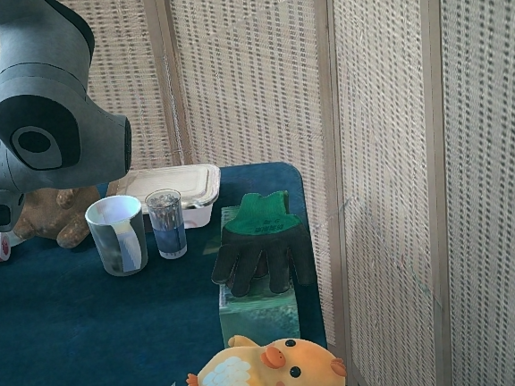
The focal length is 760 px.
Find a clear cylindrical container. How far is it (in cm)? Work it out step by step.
Location: (162, 229)
Endpoints: (155, 236), (184, 230)
Apparent span = √((184 - 155)² + (236 - 230)²) = 30 px
Physical span ≈ 4.4 cm
Distance from the camera = focal length × physical span / apparent span = 760 × 4.4 / 30 = 111.5 cm
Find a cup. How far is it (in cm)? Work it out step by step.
Location: (122, 223)
Endpoints: (108, 196), (134, 273)
Apparent span = √((134 - 108)² + (273 - 196)²) = 81 px
Physical span ≈ 12.0 cm
Distance from the camera = focal length × physical span / apparent span = 760 × 12.0 / 81 = 112.6 cm
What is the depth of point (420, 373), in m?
1.46
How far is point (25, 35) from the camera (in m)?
0.82
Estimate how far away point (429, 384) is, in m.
1.43
